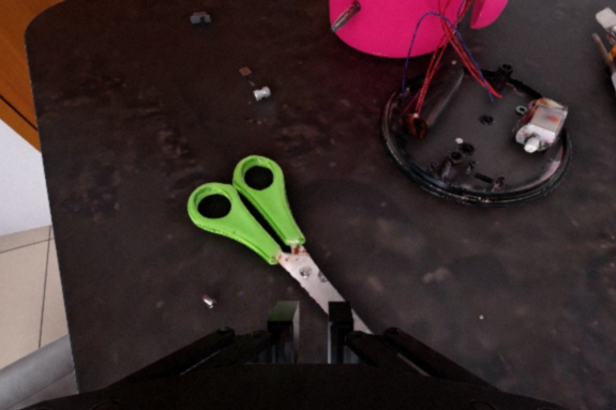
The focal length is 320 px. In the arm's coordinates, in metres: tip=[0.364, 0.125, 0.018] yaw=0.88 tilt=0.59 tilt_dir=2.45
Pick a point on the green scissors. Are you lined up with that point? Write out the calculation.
Green scissors: pixel (273, 209)
Spot straight below the gripper: (317, 337)
Offset right in the image ~ -0.024 m
Offset up in the image ~ 0.065 m
Image right, in the arm's axes = (cos(yaw), sin(yaw)) = (cos(0.88), sin(0.88)) = (0.637, 0.771)
Image up, in the arm's axes = (-sin(yaw), cos(yaw)) = (-0.771, 0.637)
Move = offset right * image right + offset up * image up = -0.024 * (0.637, 0.771) + 0.065 * (-0.771, 0.637) = (-0.065, 0.023) m
Goal = tip + move = (0.364, 0.125) + (-0.065, 0.023) = (0.299, 0.148) m
Distance to move = sqrt((-0.065)**2 + 0.023**2) = 0.069 m
Lined up (within 0.02 m)? 0.069 >= 0.02, so no
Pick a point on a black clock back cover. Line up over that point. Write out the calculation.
Black clock back cover: pixel (455, 108)
Spot straight below the gripper: (317, 337)
Offset right in the image ~ 0.090 m
Offset up in the image ~ 0.146 m
Image right, in the arm's axes = (cos(yaw), sin(yaw)) = (cos(0.88), sin(0.88)) = (0.637, 0.771)
Image up, in the arm's axes = (-sin(yaw), cos(yaw)) = (-0.771, 0.637)
Move = offset right * image right + offset up * image up = 0.090 * (0.637, 0.771) + 0.146 * (-0.771, 0.637) = (-0.055, 0.162) m
Goal = tip + move = (0.364, 0.125) + (-0.055, 0.162) = (0.309, 0.287) m
Distance to move = sqrt((-0.055)**2 + 0.162**2) = 0.171 m
Already lined up (within 0.02 m)? 0.171 >= 0.02, so no
